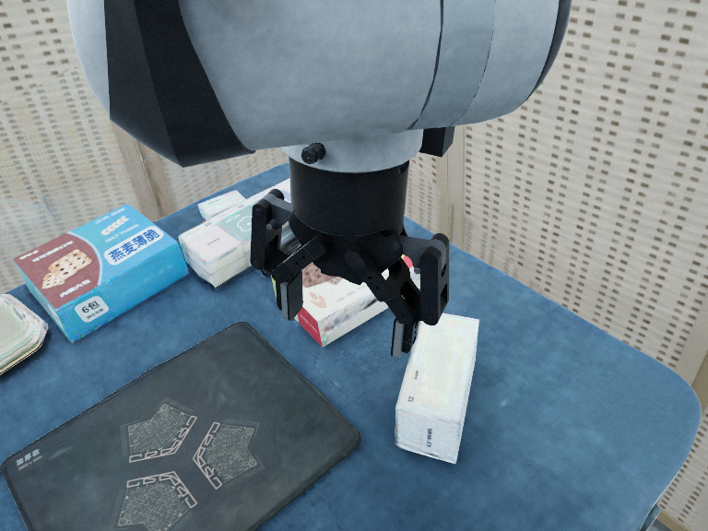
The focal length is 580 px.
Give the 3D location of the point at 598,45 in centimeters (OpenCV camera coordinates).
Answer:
(34.5, -31.0, 82.4)

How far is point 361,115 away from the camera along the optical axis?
20.5cm

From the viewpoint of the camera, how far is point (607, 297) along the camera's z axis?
1.036 m

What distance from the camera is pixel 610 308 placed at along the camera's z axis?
1044mm

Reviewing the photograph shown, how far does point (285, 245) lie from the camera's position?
0.739 metres

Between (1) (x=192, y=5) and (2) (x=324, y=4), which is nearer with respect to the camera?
(1) (x=192, y=5)

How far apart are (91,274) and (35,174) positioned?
512mm

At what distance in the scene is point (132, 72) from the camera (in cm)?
16.9

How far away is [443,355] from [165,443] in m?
0.282

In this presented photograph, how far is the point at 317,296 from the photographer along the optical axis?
0.660 m

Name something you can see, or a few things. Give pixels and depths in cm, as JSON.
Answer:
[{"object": "blue cookie box", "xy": [110, 265], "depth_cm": 69.5}, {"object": "white box", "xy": [424, 390], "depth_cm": 53.0}, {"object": "dark gray mousepad", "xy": [176, 427], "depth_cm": 57.9}]

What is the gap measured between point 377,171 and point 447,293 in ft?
0.371

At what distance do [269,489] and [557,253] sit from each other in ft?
2.407

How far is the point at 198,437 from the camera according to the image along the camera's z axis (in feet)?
1.867

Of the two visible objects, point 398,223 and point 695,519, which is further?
point 695,519

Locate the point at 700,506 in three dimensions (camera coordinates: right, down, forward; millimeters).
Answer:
(663, 462, 1118)

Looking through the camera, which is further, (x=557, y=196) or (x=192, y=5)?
(x=557, y=196)

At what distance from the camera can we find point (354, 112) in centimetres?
20.3
